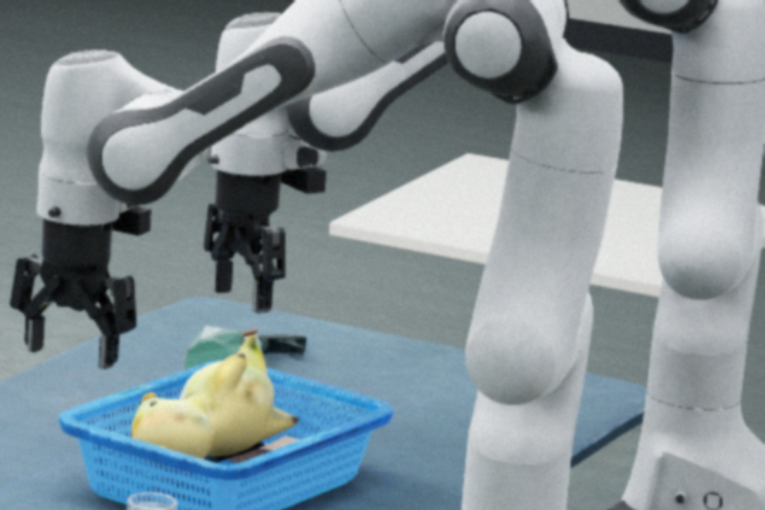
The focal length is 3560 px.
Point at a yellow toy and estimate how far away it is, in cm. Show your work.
Position in the image: (219, 392)
Endpoints: (191, 376), (229, 454)
Size in pixels = √((229 - 191)² + (454 - 376)²) = 87 px
Real size ≈ 10.2 cm
Distance from the camera = focal length · real size / size in pixels = 3560 · 10.2 / 87 = 417.4 cm
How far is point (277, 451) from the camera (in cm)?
405.7
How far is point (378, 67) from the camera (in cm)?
366.8
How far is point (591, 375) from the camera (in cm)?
474.0
